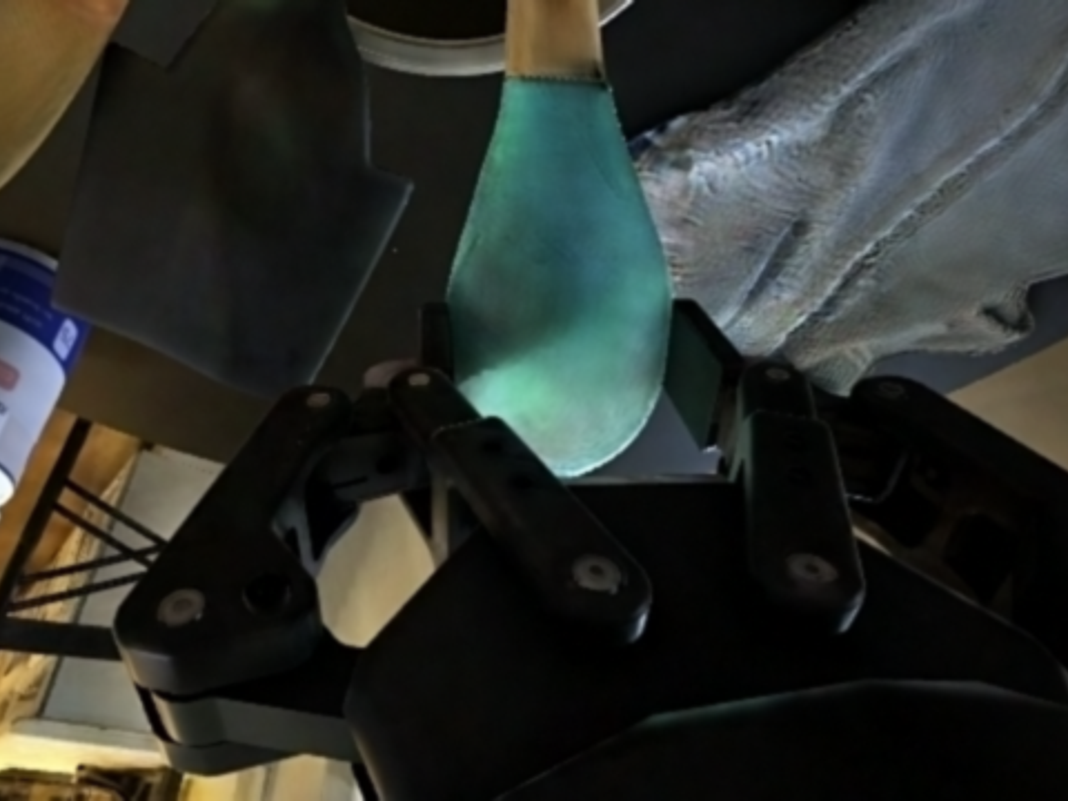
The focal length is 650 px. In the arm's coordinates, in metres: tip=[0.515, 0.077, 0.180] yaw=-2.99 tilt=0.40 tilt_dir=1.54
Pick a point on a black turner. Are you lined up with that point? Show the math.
Black turner: pixel (254, 277)
Going straight down, the gripper lands: above the picture
Offset right in the picture: about -0.087 m
Offset up in the picture: about -0.010 m
Picture right, in the arm's axes = (cos(yaw), sin(yaw)) = (cos(-2.99), sin(-2.99)) = (-0.989, -0.151)
Picture up, in the arm's axes = (-sin(yaw), cos(yaw)) = (0.151, -0.989)
Move = offset right * picture right + offset up * picture up = -0.087 * (-0.989, -0.151) + (-0.010) * (0.151, -0.989) = (0.085, 0.023) m
Target = tip + move = (0.515, 0.077) + (0.085, 0.023) = (0.600, 0.100) m
Distance to move = sqrt(0.085^2 + 0.023^2) = 0.088 m
Lined up (within 0.02 m)? 0.088 >= 0.02, so no
